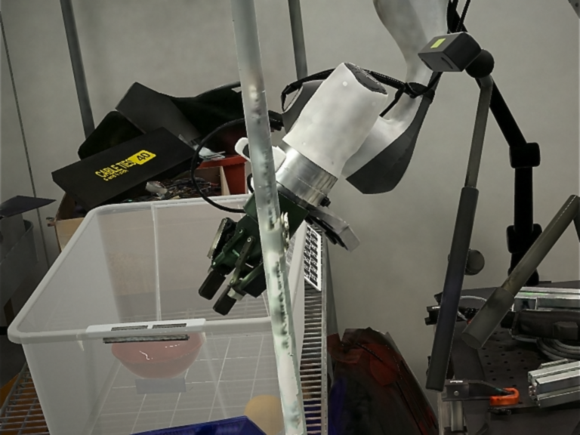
Of the point at [286, 273] and the black box at [152, 152], the camera is closer to the point at [286, 273].
Relative to the point at [319, 171], the point at [556, 302] is further back by 0.44 m.
The estimated depth of the point at [21, 124] from the camera is 2.71 m.
Between the point at [162, 160] and the black box at [152, 152], the distance is 0.04 m.
